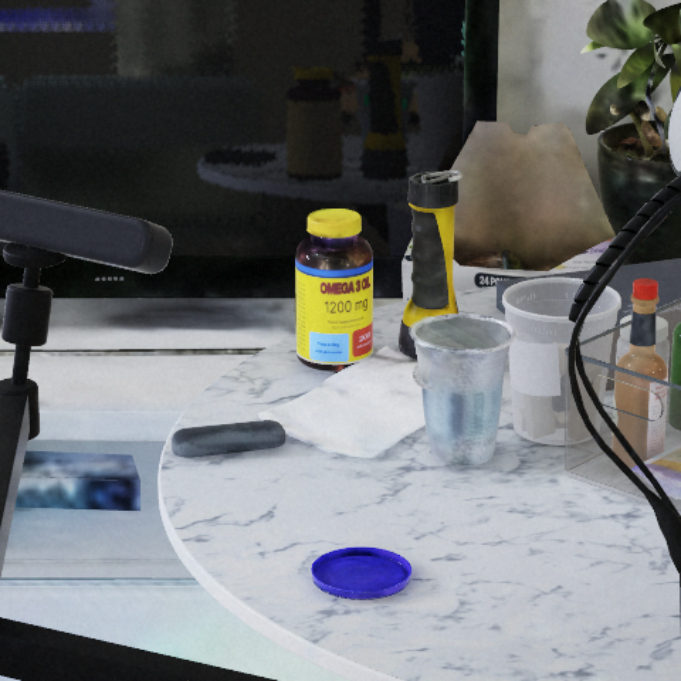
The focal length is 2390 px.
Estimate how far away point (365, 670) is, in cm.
190.5
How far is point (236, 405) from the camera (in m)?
2.41
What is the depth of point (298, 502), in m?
2.19
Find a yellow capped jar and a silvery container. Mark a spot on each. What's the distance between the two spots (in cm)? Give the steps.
Yellow capped jar: at (346, 317), depth ≈ 247.1 cm
Silvery container: at (478, 363), depth ≈ 222.2 cm
Difference in the image plane ≈ 13.3 cm
Depth difference = 247.1 − 222.2 = 24.9 cm
Total distance = √(difference in the image plane² + depth difference²) = √(13.3² + 24.9²) = 28.2 cm
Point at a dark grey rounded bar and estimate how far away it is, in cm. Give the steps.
Position in the image: (251, 440)
Edge pixels: (170, 444), (285, 433)
Size in pixels = √((285 − 170)² + (444 − 433)²) = 116 px
Real size ≈ 11.2 cm
Distance = focal length × real size / size in pixels = 2390 × 11.2 / 116 = 230.8 cm
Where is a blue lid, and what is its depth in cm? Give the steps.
Position in the image: (329, 572)
Edge pixels: (312, 573), (411, 573)
Size in pixels = 411 − 312 = 99 px
Real size ≈ 8.5 cm
Distance = focal length × real size / size in pixels = 2390 × 8.5 / 99 = 205.2 cm
